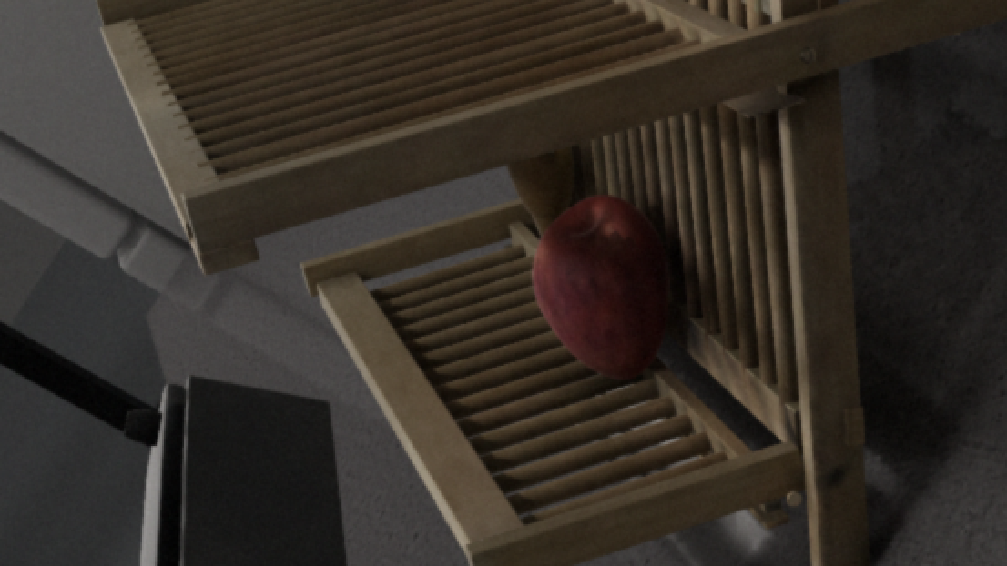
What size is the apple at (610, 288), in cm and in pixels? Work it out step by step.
True span ≈ 6.9 cm
Edge pixels: (560, 214), (655, 356)
Span in pixels = √((655 − 560)² + (356 − 214)²) = 171 px
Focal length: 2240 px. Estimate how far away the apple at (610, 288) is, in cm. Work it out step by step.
Depth = focal length × true span ÷ span in pixels = 2240 × 6.9 ÷ 171 = 90.4 cm
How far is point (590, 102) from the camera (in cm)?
70.2
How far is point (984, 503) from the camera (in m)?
0.754
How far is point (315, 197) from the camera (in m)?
0.688
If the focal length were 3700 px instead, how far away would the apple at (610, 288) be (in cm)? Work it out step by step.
Depth = focal length × true span ÷ span in pixels = 3700 × 6.9 ÷ 171 = 149.3 cm
